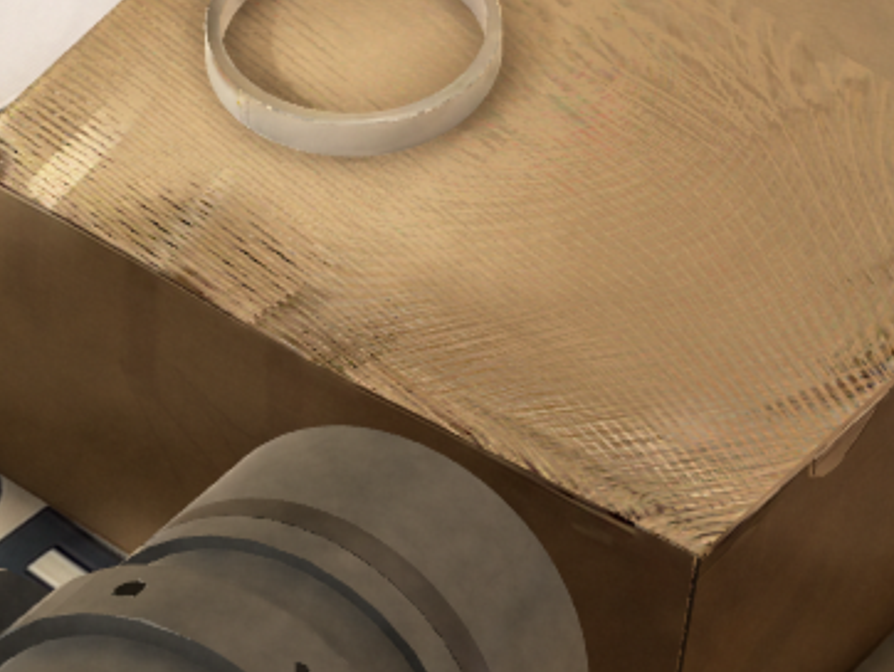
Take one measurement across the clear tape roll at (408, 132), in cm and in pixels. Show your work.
True span ≈ 8.4 cm
Edges: (204, 40), (500, 40)
Span in pixels = 500 - 204 = 296 px
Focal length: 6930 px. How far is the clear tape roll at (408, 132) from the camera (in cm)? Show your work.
Depth = focal length * true span / span in pixels = 6930 * 8.4 / 296 = 196.7 cm
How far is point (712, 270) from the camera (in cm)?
191.6
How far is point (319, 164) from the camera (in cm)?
194.1
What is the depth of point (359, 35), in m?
1.976
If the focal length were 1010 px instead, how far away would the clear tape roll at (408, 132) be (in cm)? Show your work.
Depth = focal length * true span / span in pixels = 1010 * 8.4 / 296 = 28.7 cm
